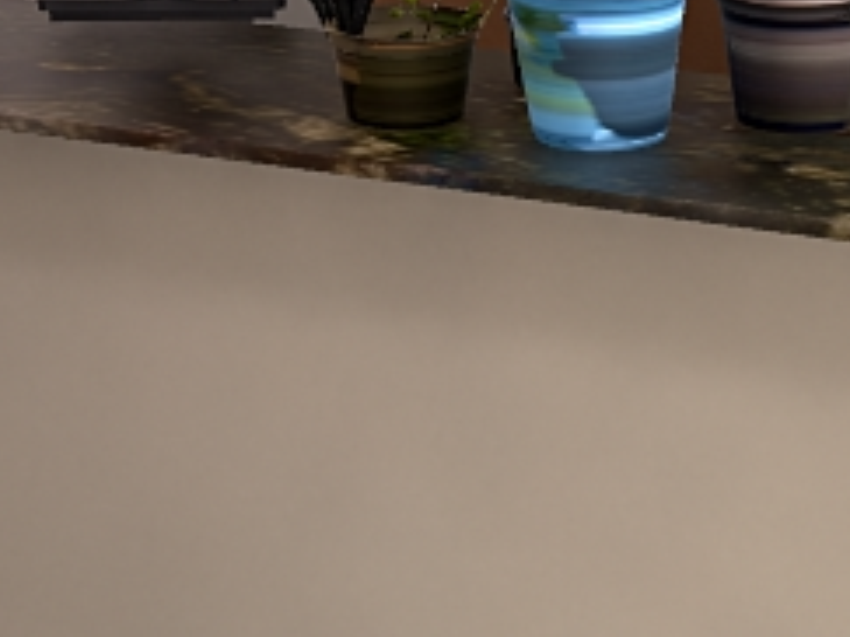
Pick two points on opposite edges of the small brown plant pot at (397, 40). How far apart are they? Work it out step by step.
Physical span ≈ 9.9 cm
Edge pixels: (335, 56), (472, 56)
Span in the image = 472 − 335 = 137 px
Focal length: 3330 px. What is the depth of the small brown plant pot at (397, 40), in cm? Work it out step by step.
Depth = focal length × physical span ÷ span in the image = 3330 × 9.9 ÷ 137 = 240.6 cm
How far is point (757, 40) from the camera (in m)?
2.409
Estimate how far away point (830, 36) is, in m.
2.402
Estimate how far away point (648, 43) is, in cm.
235.5
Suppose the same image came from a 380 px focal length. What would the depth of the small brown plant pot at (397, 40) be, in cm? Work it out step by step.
Depth = focal length × physical span ÷ span in the image = 380 × 9.9 ÷ 137 = 27.5 cm
